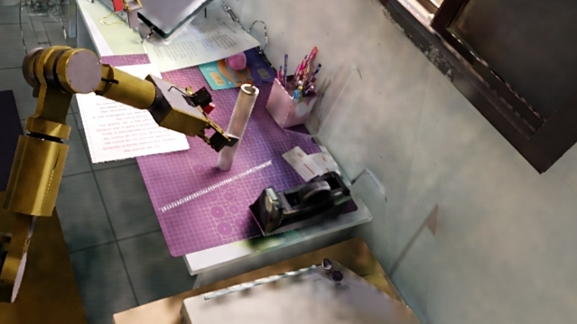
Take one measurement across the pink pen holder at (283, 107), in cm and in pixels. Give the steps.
Real size: about 10.9 cm
Edge pixels: (269, 95), (311, 109)
Size in pixels = sqrt((311 - 269)^2 + (109 - 95)^2) = 44 px
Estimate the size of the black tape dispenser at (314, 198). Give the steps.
Real size: about 21.0 cm
Edge pixels: (252, 215), (350, 190)
Size in pixels = sqrt((350 - 252)^2 + (215 - 190)^2) = 101 px
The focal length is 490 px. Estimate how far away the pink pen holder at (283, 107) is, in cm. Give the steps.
Distance = focal length * real size / size in pixels = 490 * 10.9 / 44 = 121.4 cm
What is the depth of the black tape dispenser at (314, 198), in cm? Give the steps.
Distance = focal length * real size / size in pixels = 490 * 21.0 / 101 = 101.9 cm
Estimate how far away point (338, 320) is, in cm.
95.0
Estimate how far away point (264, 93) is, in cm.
131.5
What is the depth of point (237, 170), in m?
1.109
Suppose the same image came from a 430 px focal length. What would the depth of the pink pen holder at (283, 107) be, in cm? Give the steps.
Distance = focal length * real size / size in pixels = 430 * 10.9 / 44 = 106.5 cm
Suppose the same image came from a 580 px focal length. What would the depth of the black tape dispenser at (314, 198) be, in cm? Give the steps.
Distance = focal length * real size / size in pixels = 580 * 21.0 / 101 = 120.6 cm
